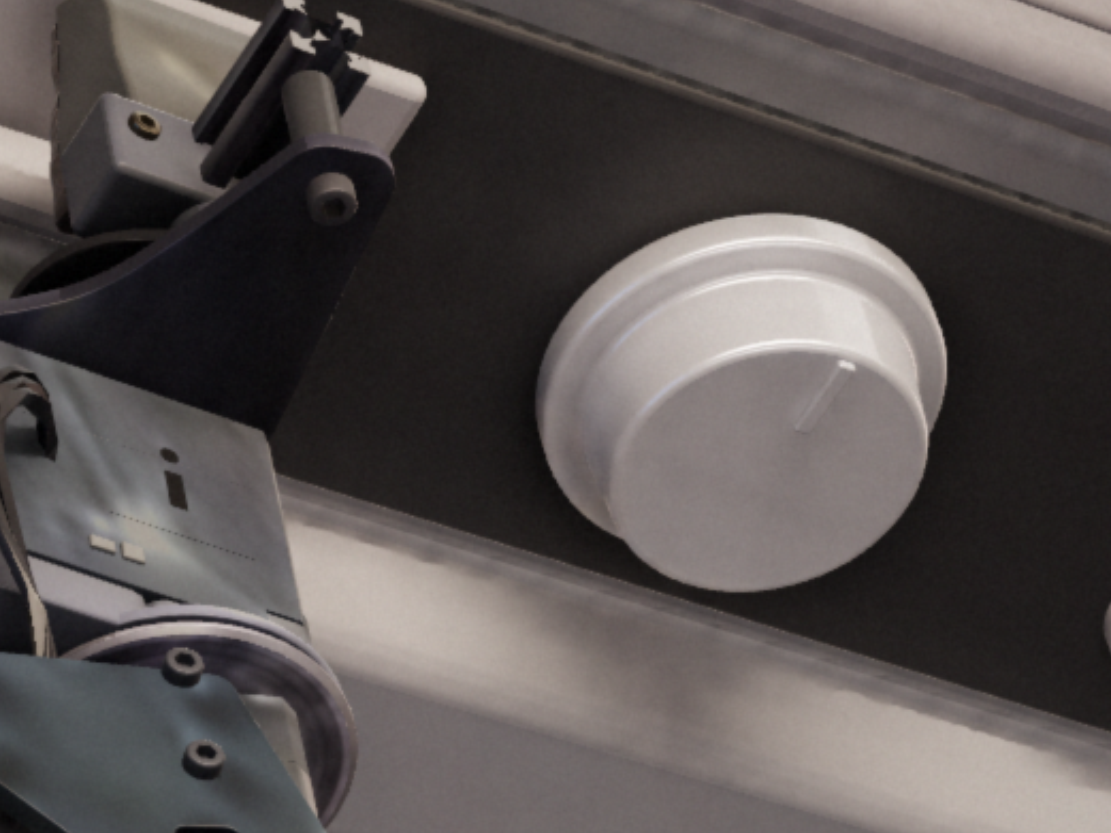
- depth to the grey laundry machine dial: 930 mm.
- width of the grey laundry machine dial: 47 mm.
